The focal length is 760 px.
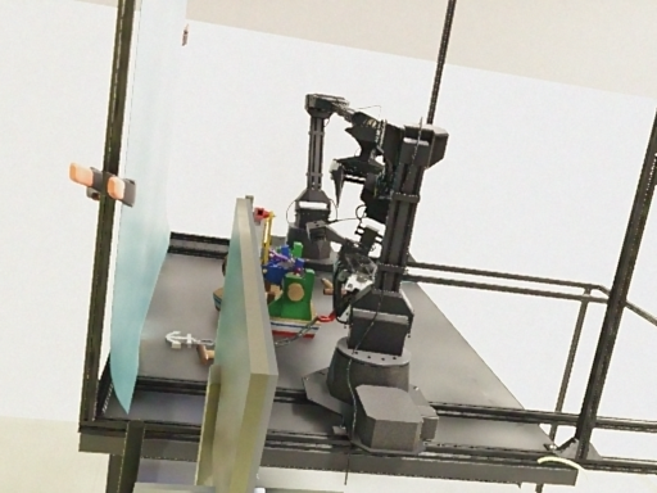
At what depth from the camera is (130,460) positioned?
0.698 meters

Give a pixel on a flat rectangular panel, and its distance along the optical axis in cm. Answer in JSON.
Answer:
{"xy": [239, 396], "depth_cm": 56.1}

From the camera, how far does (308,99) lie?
207.0cm

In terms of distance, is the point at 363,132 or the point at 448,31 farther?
the point at 448,31

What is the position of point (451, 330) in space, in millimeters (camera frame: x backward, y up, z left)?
(-1791, -197, -288)

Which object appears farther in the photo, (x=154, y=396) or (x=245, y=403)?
(x=154, y=396)

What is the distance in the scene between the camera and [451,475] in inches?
45.77

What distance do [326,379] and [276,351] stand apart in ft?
0.749

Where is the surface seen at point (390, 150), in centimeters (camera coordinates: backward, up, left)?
(-113.4, 14.2, -9.3)

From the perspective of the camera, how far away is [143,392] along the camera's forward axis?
121.8 centimetres

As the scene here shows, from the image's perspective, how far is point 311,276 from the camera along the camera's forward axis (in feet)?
5.081

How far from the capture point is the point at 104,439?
3.501ft

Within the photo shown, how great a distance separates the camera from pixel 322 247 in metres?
2.094

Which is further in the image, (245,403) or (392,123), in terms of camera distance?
(392,123)

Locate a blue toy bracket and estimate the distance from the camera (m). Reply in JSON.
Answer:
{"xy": [273, 270], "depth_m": 1.601}

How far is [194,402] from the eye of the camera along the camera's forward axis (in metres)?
1.212

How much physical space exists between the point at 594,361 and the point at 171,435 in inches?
25.35

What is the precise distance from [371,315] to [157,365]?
394 millimetres

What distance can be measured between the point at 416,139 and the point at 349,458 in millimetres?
473
